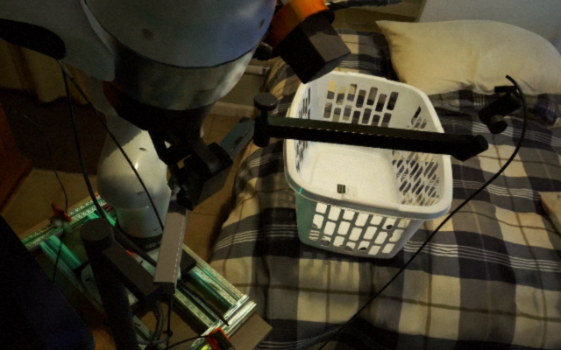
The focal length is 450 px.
1. Looking at this photo, is point x=485, y=322 or point x=168, y=265 farther from where the picture was taken?
A: point x=168, y=265
B: point x=485, y=322
B
2. What distance separates point x=557, y=339 from the camera?
A: 1.144m
B: 0.616m
A
3. So how far away from us is the white laundry basket @ x=360, y=214 in this picture?
A: 0.835m
B: 3.150m
C: 2.024m
D: 1.300m
D
4. Quick sanity check: point x=121, y=106 more than 0.5m out from the camera?
A: Yes
B: No
B
5. Of the two, point x=52, y=311 and point x=502, y=300, which one is farther back?
A: point x=52, y=311
B: point x=502, y=300
B
